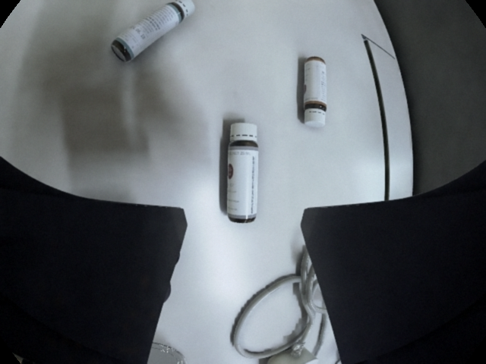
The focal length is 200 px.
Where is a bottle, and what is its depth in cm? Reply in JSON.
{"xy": [245, 200], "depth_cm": 14.9}
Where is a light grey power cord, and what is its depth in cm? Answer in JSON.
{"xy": [307, 290], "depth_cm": 19.3}
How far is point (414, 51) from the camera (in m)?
0.265
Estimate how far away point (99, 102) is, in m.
0.119
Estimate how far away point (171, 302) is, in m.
0.154
